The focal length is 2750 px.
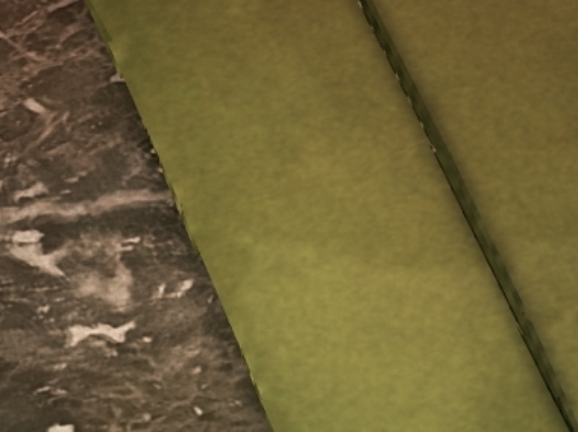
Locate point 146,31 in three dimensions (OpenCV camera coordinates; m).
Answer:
(-0.045, -0.059, 0.876)

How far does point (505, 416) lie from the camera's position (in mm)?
800

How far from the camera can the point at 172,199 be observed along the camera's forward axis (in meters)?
0.854

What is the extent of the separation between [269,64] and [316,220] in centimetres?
6.0

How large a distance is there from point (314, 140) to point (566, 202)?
0.264 ft

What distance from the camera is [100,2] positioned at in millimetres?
884

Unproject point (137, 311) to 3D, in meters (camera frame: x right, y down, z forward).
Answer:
(-0.046, 0.029, 0.833)

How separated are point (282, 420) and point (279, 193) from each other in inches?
3.06

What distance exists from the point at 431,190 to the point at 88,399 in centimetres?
12.3

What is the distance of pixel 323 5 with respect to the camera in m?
0.879

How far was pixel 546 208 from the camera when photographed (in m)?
0.835

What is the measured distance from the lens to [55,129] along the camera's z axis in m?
0.869

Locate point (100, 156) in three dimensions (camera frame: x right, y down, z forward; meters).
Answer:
(-0.059, -0.019, 0.863)

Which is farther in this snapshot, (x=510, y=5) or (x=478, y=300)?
(x=510, y=5)

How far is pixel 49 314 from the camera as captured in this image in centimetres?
83.4

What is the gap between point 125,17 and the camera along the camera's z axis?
2.885 ft

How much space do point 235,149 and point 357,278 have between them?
0.196 feet

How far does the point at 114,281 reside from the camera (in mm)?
839

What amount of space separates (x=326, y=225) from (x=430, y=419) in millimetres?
73

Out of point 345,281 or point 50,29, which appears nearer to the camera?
point 345,281
